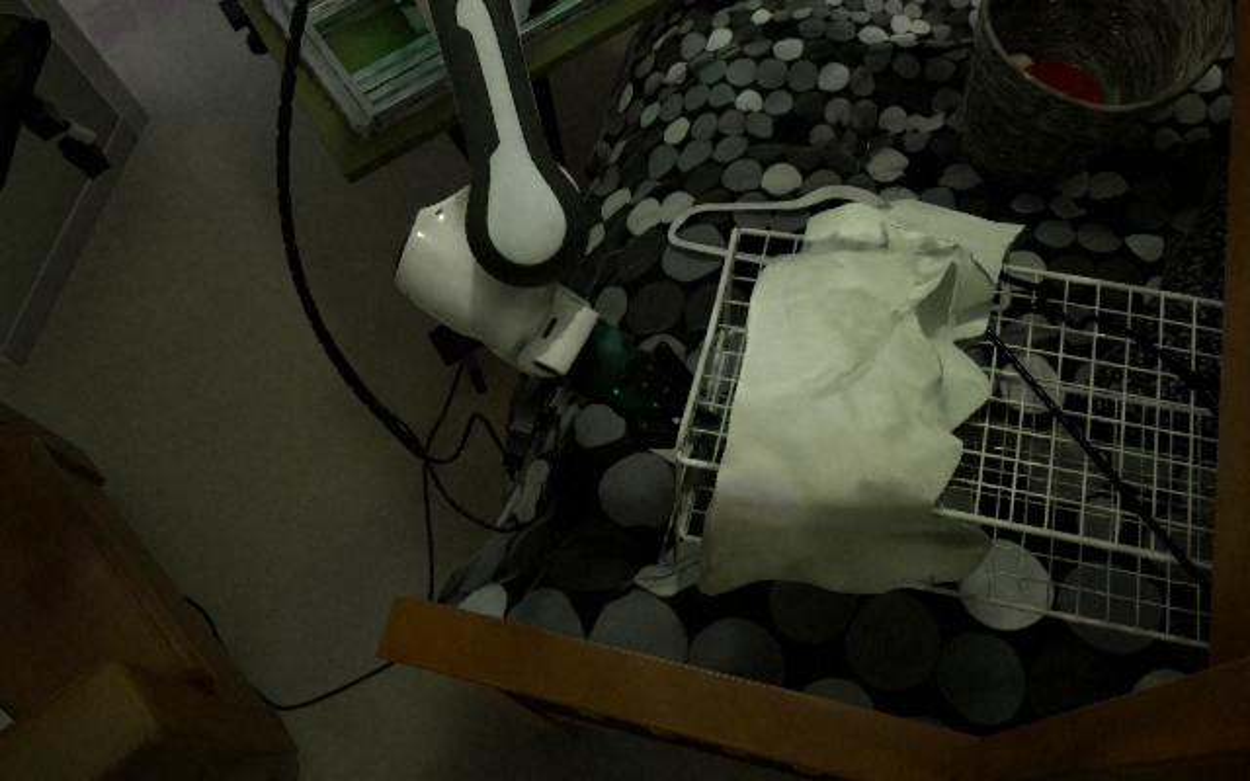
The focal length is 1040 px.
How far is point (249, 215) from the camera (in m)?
2.388
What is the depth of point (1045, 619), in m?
1.108
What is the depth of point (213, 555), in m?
2.077
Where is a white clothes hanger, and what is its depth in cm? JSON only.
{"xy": [870, 196], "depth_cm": 136.0}
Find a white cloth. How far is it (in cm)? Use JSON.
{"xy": [838, 522], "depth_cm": 87.7}
